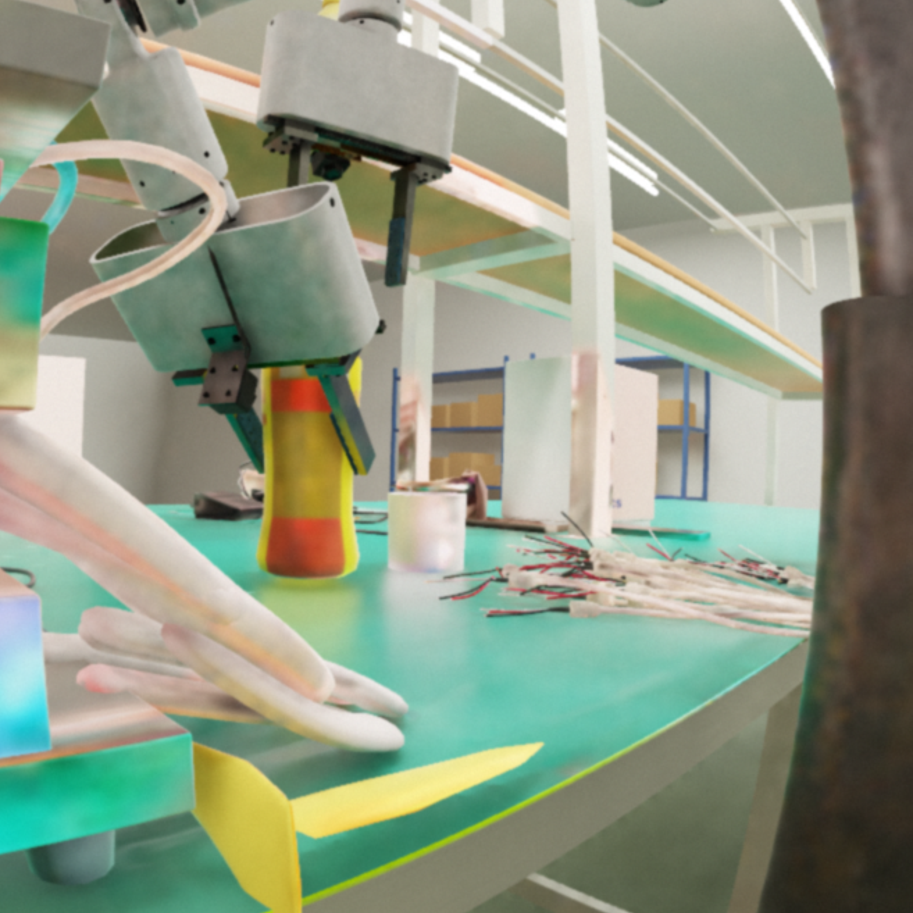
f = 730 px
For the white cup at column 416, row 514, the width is 6.2 centimetres.
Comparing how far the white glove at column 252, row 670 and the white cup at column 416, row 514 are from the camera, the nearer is the white glove.
